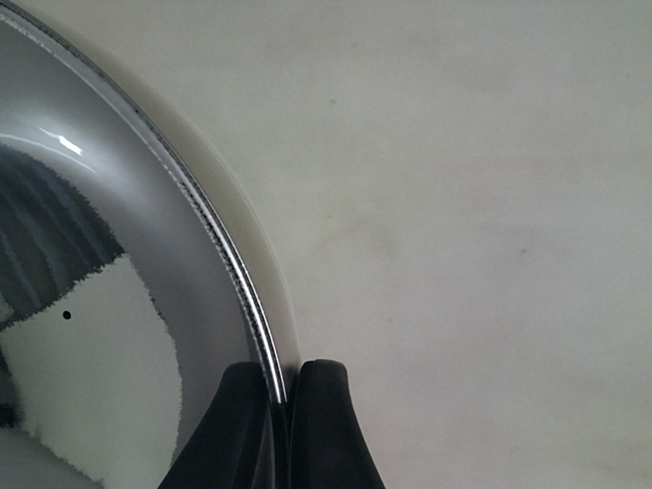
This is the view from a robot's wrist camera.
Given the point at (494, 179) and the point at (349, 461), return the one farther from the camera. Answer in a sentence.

The point at (494, 179) is the more distant one.

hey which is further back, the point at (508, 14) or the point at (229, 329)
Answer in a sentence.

The point at (508, 14) is farther.

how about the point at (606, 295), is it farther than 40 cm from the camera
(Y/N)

N.

